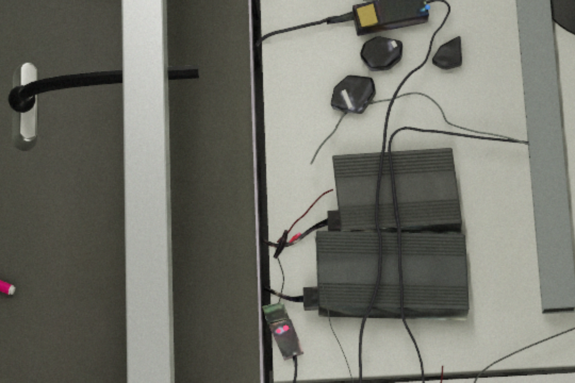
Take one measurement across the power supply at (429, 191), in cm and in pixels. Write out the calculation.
True span ≈ 9.1 cm
Opposite edges: (396, 196), (457, 188)
Span in pixels = sqrt((457 - 396)^2 + (196 - 188)^2) = 62 px
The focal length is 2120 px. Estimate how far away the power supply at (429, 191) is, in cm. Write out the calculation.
Depth = focal length * true span / span in pixels = 2120 * 9.1 / 62 = 311.2 cm
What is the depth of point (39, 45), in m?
3.302
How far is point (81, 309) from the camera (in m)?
3.178
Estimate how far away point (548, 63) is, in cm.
319.7
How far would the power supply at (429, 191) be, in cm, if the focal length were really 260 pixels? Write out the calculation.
Depth = focal length * true span / span in pixels = 260 * 9.1 / 62 = 38.2 cm
